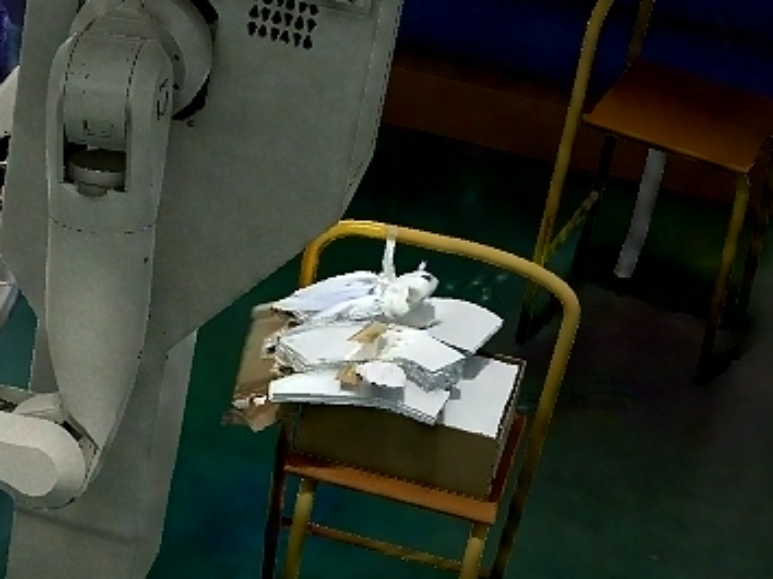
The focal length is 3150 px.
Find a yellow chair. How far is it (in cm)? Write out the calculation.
Position in the image: (418, 497)
Opposite edges: (272, 456), (517, 526)
Apparent size = sqrt((517 - 272)^2 + (526 - 456)^2) = 255 px
Real size ≈ 39.2 cm
Depth = focal length * real size / apparent size = 3150 * 39.2 / 255 = 484.2 cm
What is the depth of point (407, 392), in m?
4.515
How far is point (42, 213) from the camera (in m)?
3.571
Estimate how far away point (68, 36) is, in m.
3.416
